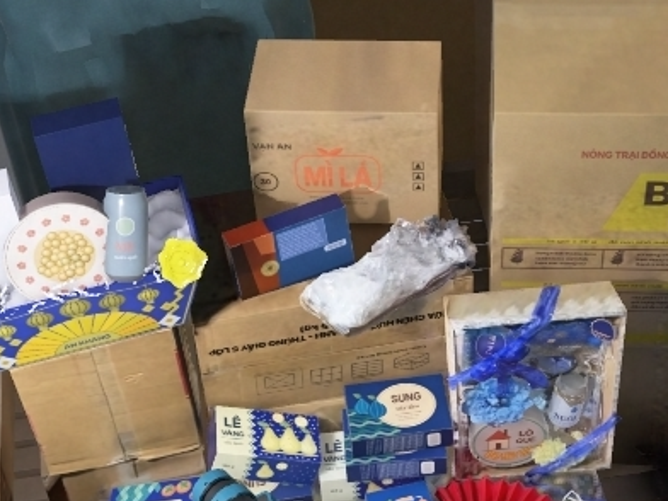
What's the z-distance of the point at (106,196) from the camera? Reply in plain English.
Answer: Measured from the camera, the point at (106,196) is 206 centimeters away.
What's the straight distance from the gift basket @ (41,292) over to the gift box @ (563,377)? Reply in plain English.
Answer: distance from the gift basket @ (41,292) to the gift box @ (563,377) is roughly 79 centimeters
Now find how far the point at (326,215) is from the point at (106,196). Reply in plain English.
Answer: Straight-line distance, the point at (106,196) to the point at (326,215): 34 centimeters.
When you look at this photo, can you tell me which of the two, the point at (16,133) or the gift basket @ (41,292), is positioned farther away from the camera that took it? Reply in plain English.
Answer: Of the pair the point at (16,133) and the gift basket @ (41,292), the one farther out is the point at (16,133).
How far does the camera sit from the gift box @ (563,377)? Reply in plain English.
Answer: The camera sees the gift box @ (563,377) at a depth of 235 centimeters.
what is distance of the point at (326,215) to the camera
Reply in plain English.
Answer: The point at (326,215) sits 224 centimeters from the camera.
